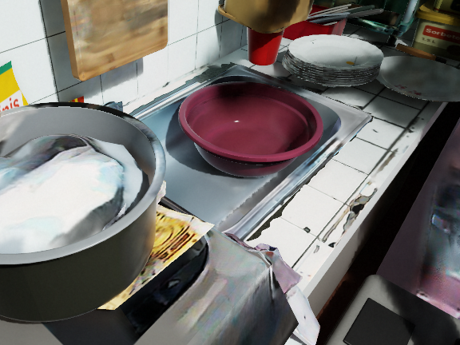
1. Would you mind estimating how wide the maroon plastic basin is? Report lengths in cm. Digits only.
31.1
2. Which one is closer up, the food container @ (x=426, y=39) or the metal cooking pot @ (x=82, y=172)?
metal cooking pot
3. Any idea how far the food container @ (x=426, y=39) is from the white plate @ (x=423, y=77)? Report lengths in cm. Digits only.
20.3
